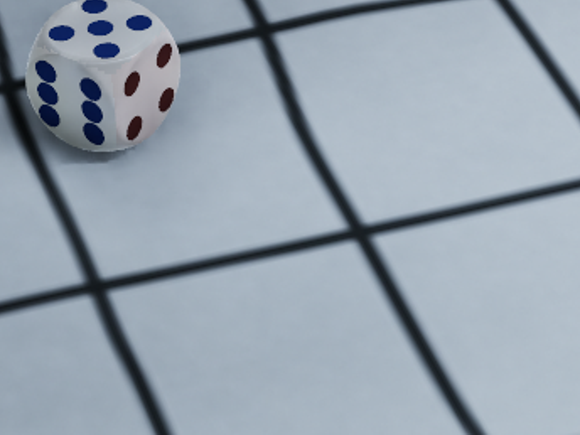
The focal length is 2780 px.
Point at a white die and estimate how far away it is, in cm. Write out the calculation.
Location: (103, 46)
Endpoints: (29, 59), (177, 88)
Size in the image = √((177 − 29)² + (88 − 59)²) = 151 px
Real size ≈ 2.2 cm
Depth = focal length × real size / size in the image = 2780 × 2.2 / 151 = 40.5 cm
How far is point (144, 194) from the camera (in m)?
0.381
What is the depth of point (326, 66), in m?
0.402
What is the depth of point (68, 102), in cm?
38.6
